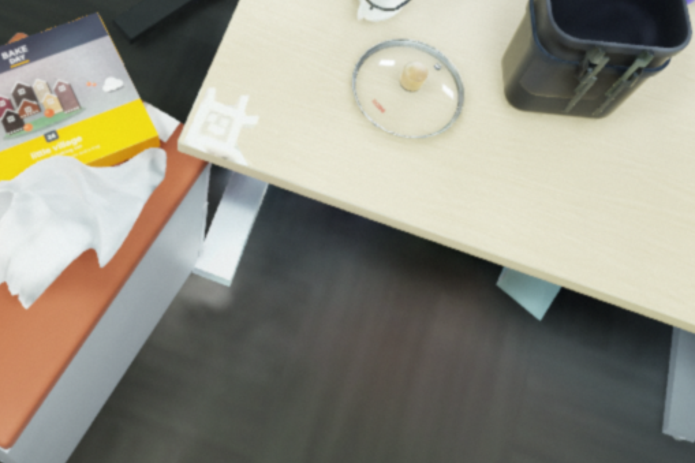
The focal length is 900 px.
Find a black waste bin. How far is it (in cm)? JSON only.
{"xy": [526, 48], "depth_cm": 123.5}
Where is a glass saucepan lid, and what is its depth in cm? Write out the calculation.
Location: (393, 86)
Opposite edges: (368, 49), (447, 128)
Apparent span = sqrt((447 - 368)**2 + (128 - 49)**2) = 112 px
Physical span ~ 16.8 cm
Depth = focal length * physical span / apparent span = 900 * 16.8 / 112 = 135.0 cm
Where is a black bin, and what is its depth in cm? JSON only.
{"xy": [593, 0], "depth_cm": 125.1}
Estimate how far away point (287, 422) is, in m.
1.834
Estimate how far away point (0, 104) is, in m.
1.409
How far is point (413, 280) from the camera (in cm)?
199.8
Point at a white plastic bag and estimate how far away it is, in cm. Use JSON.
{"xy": [60, 224], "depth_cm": 109.9}
